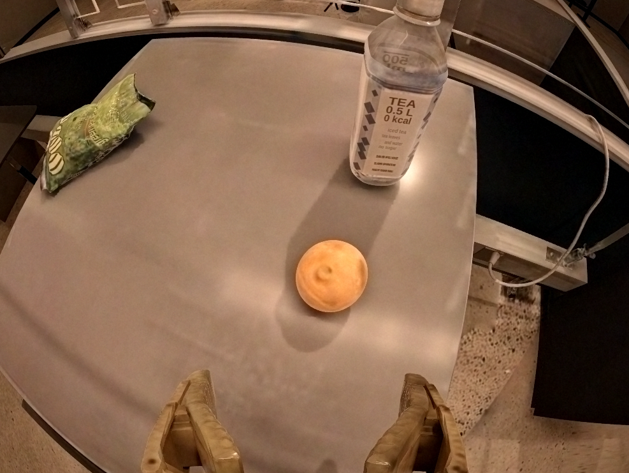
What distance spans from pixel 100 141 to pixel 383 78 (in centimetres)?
34.0

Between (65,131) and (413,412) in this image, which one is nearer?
(413,412)

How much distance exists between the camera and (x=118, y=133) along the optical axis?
0.301 m

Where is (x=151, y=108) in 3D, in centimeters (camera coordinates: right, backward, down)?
(-20.4, -31.4, -16.1)

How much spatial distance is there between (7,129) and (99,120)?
1063mm

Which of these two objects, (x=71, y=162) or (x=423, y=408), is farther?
(x=71, y=162)

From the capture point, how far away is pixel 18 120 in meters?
0.698

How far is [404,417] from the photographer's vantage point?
9.3 cm

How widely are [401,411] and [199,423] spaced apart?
9.6 centimetres

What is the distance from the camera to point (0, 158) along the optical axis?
0.626 meters

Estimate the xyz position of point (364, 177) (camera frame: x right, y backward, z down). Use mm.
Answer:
(49, -287, -58)

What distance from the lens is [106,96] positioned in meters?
0.320

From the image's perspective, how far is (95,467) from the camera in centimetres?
28.5

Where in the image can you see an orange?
(320, 276)

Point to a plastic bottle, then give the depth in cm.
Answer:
(387, 89), 18.6 cm

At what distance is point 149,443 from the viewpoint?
0.233 feet

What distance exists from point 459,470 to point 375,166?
0.810 feet

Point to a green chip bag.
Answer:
[122, 102]

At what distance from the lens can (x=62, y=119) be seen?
31.8 cm

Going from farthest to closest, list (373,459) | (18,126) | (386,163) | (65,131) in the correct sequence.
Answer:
(18,126) → (65,131) → (386,163) → (373,459)
